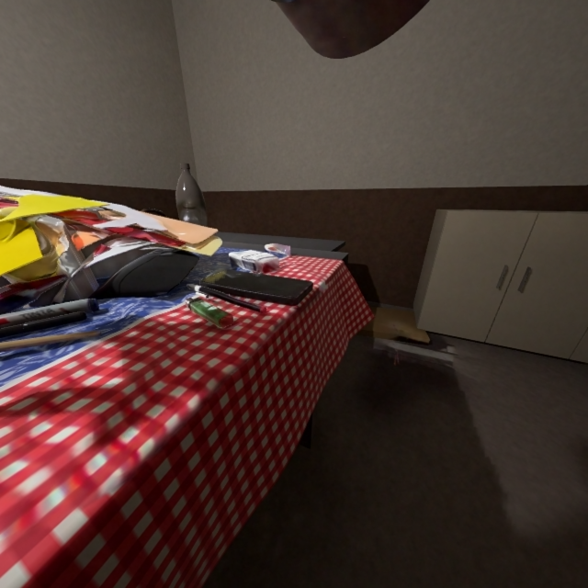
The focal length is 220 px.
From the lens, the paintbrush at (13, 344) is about 18.9 cm away.
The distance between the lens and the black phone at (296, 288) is 31.6 cm.
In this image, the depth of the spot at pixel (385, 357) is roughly 134.1 cm.
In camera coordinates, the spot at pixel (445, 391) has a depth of 110.1 cm.
